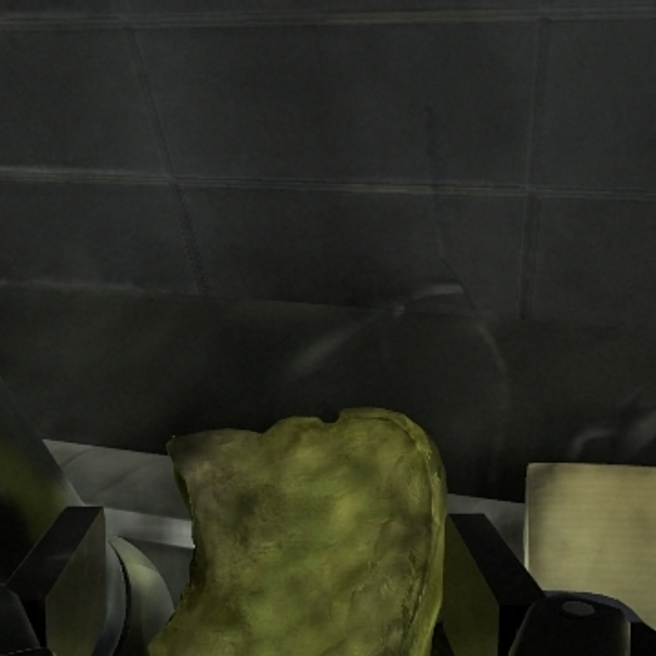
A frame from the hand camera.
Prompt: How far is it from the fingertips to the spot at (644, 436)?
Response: about 11.4 centimeters

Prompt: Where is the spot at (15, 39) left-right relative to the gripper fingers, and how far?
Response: left: 6.7 centimeters

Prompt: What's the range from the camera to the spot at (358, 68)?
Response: about 20.8 centimeters

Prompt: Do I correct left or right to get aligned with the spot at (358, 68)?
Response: right

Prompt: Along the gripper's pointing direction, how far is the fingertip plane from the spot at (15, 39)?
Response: about 8.2 centimeters

